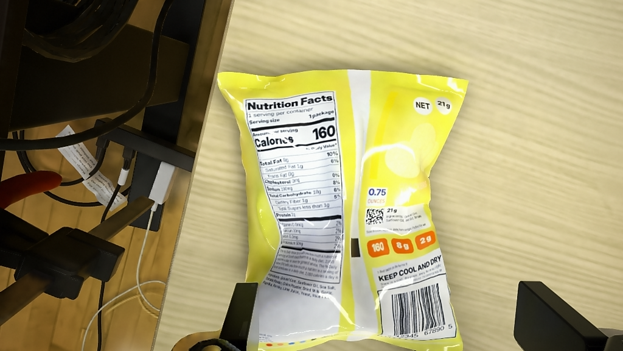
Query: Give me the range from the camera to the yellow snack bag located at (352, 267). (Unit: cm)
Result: Roughly 22.8cm from the viewpoint.
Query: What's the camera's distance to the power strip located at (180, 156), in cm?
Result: That's 83.8cm.
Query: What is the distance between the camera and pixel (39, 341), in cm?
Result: That's 105.3cm.
